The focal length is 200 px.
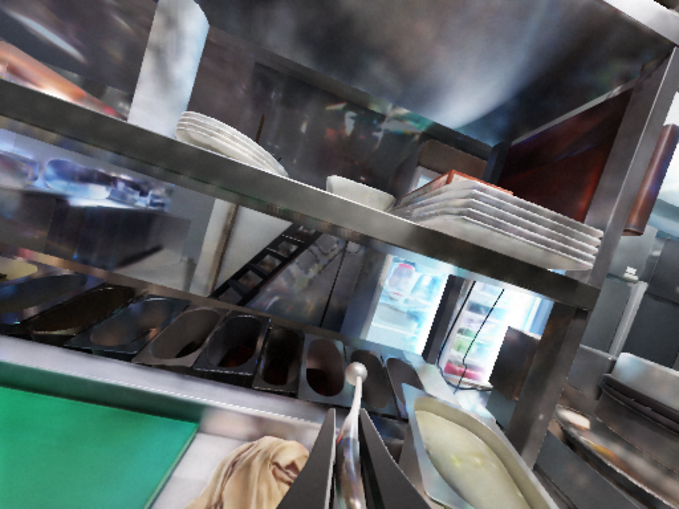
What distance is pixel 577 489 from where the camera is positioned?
36.9 centimetres

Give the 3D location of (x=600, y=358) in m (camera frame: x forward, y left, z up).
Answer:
(0.444, -0.591, -0.236)

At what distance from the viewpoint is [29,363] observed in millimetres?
276

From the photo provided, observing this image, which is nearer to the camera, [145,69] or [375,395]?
[145,69]

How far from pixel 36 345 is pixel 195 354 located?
215mm

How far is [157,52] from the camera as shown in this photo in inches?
12.42

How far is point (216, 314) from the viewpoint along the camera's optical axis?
0.477 m

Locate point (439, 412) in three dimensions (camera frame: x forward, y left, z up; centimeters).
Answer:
(32.8, -16.7, -26.5)

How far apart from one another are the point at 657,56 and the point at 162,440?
0.916 meters

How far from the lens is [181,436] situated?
0.913ft

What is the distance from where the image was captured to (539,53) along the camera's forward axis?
0.340 m

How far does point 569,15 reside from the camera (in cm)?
28.6

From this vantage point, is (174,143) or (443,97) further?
(443,97)

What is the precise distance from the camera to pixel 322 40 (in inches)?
17.09

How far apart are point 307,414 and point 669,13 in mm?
809

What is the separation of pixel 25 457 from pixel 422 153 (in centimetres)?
160.0

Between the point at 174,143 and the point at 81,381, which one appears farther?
the point at 81,381

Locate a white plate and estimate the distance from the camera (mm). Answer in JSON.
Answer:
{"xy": [455, 194], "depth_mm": 260}

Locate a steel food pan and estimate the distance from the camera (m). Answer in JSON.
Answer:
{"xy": [287, 341], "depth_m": 0.511}
